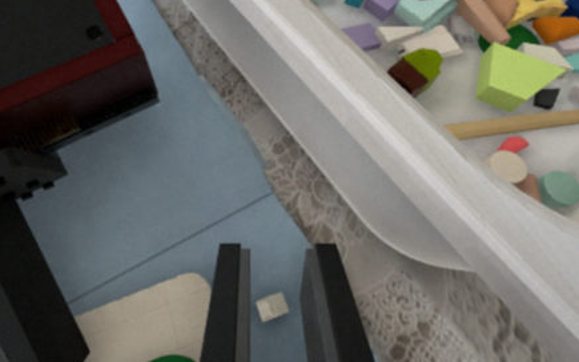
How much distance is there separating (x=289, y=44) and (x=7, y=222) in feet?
0.341

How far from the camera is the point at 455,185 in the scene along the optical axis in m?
0.065

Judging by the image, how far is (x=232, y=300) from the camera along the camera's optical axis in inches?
3.42

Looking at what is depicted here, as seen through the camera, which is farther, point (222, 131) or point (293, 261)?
point (222, 131)

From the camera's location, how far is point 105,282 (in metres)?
0.135

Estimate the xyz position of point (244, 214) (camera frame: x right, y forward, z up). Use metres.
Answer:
(-0.022, 0.151, -0.016)

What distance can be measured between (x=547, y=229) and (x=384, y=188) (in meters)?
0.047

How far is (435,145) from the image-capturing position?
68 millimetres

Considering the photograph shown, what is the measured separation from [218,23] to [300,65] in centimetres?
9.7

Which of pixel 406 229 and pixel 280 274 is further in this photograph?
pixel 280 274

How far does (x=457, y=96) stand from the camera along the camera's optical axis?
0.601 feet

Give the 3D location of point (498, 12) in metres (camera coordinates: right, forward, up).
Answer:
(0.114, 0.191, 0.094)

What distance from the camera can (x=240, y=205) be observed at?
0.154 meters

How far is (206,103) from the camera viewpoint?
0.559ft

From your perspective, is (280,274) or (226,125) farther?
(226,125)

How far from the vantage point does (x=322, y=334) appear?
8.3 cm

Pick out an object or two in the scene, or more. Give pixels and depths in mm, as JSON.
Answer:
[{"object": "lime green block", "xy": [515, 81], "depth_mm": 174}, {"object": "sage green round block", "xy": [561, 184], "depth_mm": 158}, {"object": "long tan plank", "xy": [475, 128], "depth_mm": 171}, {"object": "small white brick", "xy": [266, 305], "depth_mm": 126}]

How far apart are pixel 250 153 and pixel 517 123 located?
5.23 inches
